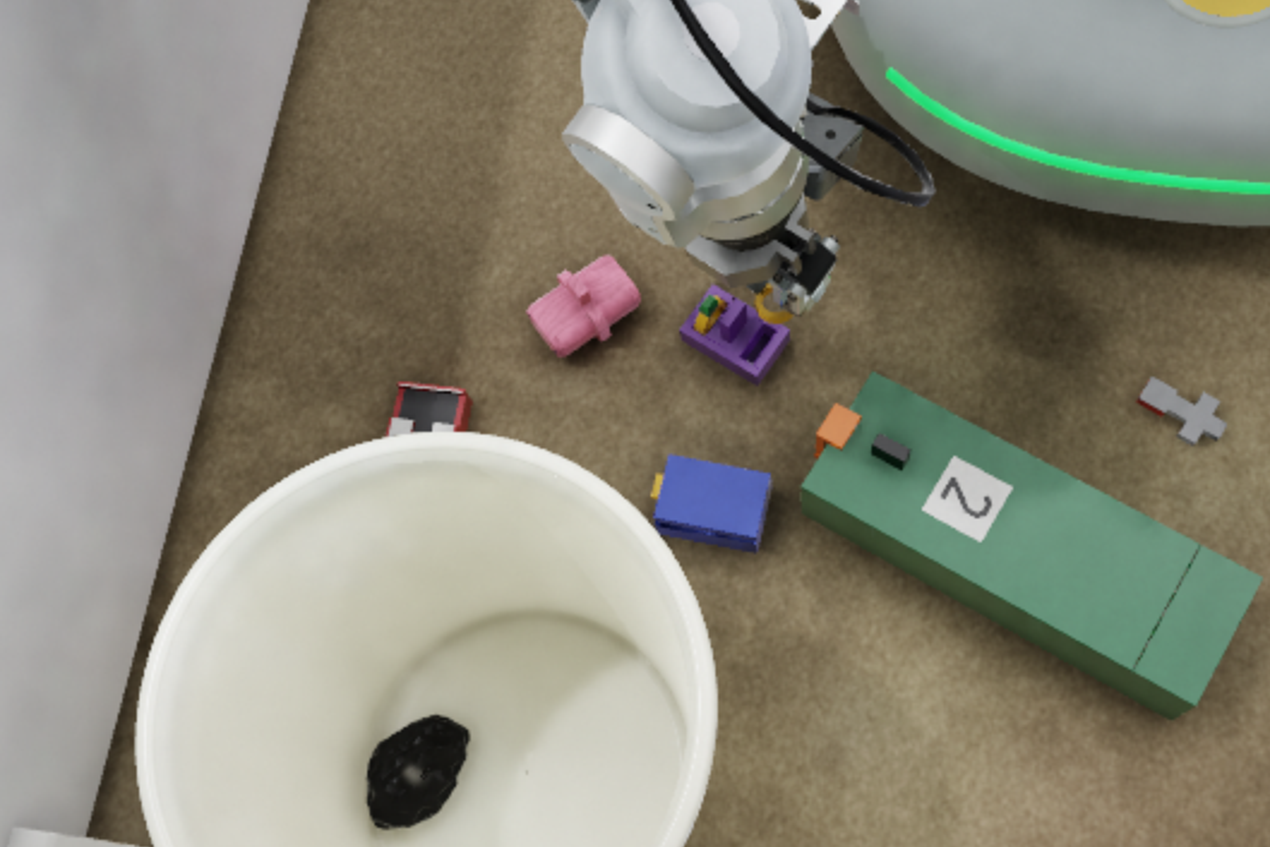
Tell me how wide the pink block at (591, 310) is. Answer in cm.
7
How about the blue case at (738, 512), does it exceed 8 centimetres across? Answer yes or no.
no
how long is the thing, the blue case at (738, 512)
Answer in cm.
7
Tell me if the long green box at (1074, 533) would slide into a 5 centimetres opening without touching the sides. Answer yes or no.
no
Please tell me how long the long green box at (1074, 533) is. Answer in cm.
27
